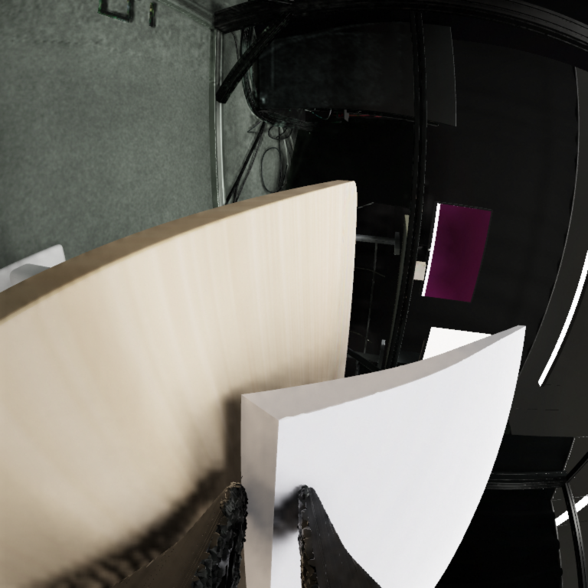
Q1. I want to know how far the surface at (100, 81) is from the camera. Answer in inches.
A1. 17.9 inches.

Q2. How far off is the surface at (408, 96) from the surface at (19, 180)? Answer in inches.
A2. 48.6 inches.

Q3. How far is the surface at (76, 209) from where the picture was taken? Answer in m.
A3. 0.508 meters.

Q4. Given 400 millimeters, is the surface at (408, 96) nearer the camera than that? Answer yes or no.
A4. No.

